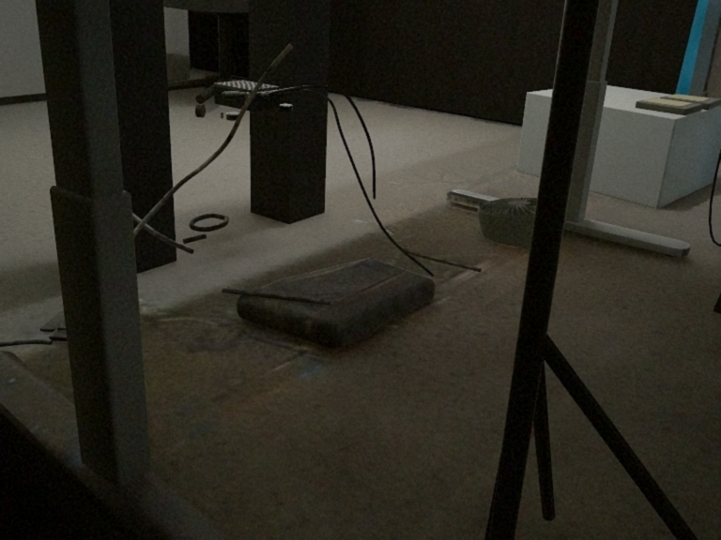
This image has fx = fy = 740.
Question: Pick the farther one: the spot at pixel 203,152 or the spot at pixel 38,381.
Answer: spot at pixel 203,152

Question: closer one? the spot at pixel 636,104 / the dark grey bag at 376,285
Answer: dark grey bag at 376,285

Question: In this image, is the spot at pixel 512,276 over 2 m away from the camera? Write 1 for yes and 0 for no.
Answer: 0

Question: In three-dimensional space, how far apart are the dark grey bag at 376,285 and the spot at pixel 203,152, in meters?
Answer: 1.36

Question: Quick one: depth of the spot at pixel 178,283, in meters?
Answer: 1.52

